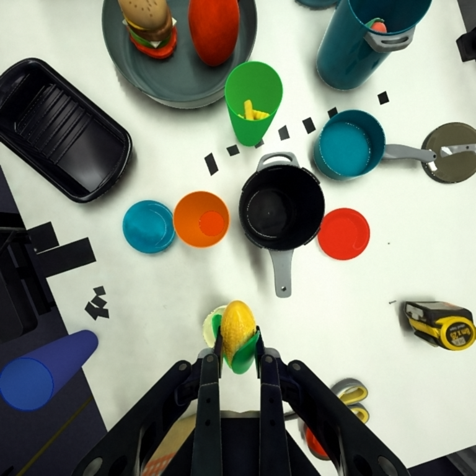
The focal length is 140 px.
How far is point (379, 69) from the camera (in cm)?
26.5
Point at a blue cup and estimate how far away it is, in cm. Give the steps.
Position in the image: (36, 379)
Edge pixels: (33, 350), (66, 383)
Size in the image = sqrt((66 - 33)**2 + (383 - 350)**2) = 47 px
Physical size ~ 7.0 cm
Distance = focal length * physical size / size in the image = 140 * 7.0 / 47 = 20.9 cm
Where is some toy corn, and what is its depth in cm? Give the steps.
Position in the image: (237, 357)
Edge pixels: (223, 343), (256, 329)
Size in the image = sqrt((256 - 223)**2 + (343 - 329)**2) = 36 px
Physical size ~ 3.3 cm
Distance = focal length * physical size / size in the image = 140 * 3.3 / 36 = 12.8 cm
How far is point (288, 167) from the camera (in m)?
0.185
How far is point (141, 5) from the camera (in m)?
0.202
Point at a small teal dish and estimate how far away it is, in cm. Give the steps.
Position in the image: (155, 225)
Edge pixels: (143, 200), (153, 253)
Size in the image = sqrt((153 - 143)**2 + (253 - 200)**2) = 54 px
Physical size ~ 9.9 cm
Distance = focal length * physical size / size in the image = 140 * 9.9 / 54 = 25.7 cm
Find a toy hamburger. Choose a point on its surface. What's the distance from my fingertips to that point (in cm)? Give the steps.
Where the fingertips would meet: pixel (239, 333), depth ~ 15.2 cm
Toy hamburger: pixel (152, 37), depth ~ 22.9 cm
Forward = object depth - fingertip depth = 22.9 - 15.2 = 7.7 cm
Right of the fingertips ~ -14.0 cm
Down from the fingertips ~ -42.6 cm
Total distance = sqrt(forward**2 + right**2 + down**2) = sqrt(7.7**2 + (-14.0)**2 + (-42.6)**2) = 45.5 cm
